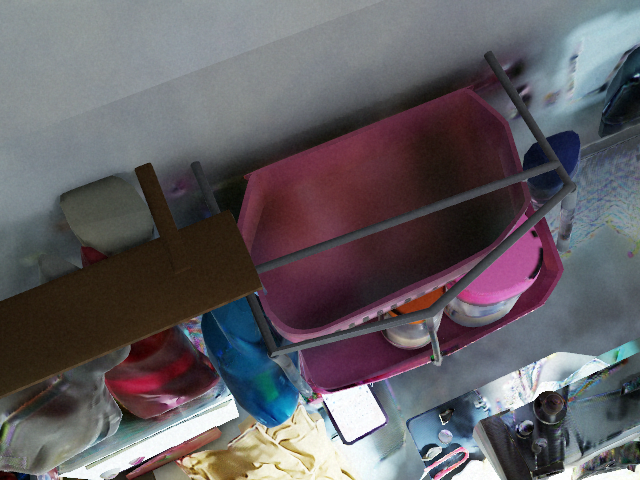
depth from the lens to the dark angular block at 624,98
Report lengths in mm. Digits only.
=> 1141
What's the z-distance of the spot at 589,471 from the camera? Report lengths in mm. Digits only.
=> 993
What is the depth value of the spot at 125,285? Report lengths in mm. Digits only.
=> 856
